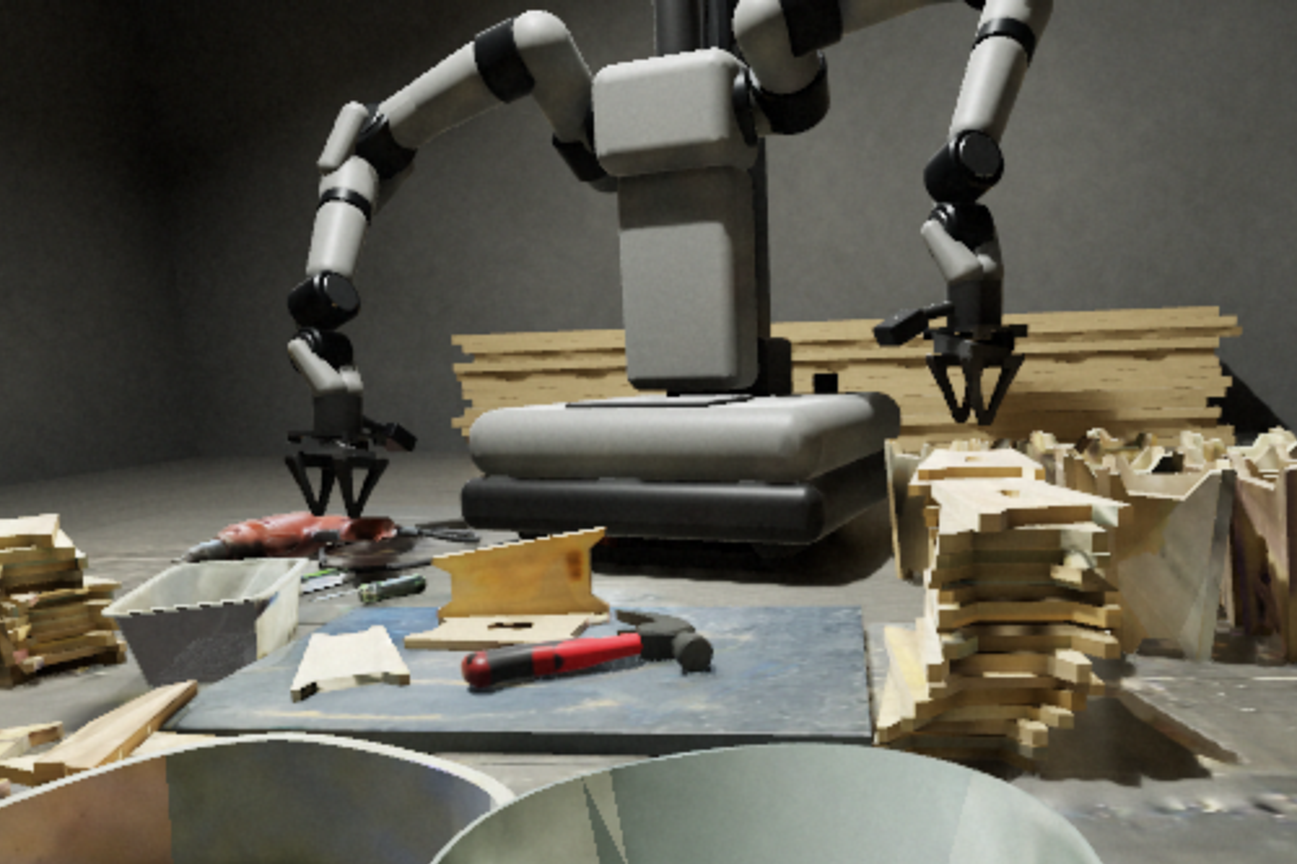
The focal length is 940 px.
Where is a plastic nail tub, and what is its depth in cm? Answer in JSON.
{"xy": [224, 626], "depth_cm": 77.2}
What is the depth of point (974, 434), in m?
2.48
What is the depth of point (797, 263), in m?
2.82
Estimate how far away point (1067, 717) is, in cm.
55.9
